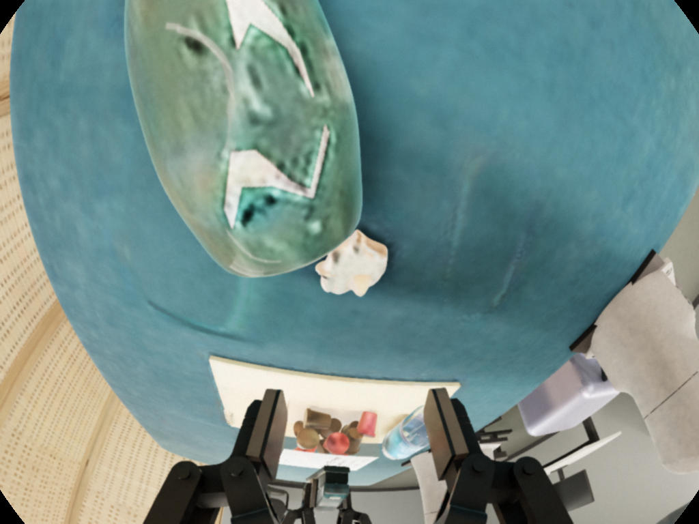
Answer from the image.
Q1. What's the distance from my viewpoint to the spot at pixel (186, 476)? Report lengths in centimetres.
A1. Approximately 6.5cm

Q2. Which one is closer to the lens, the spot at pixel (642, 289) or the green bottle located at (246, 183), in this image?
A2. The green bottle located at (246, 183)

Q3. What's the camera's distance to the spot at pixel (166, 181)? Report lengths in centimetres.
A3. Approximately 9.1cm

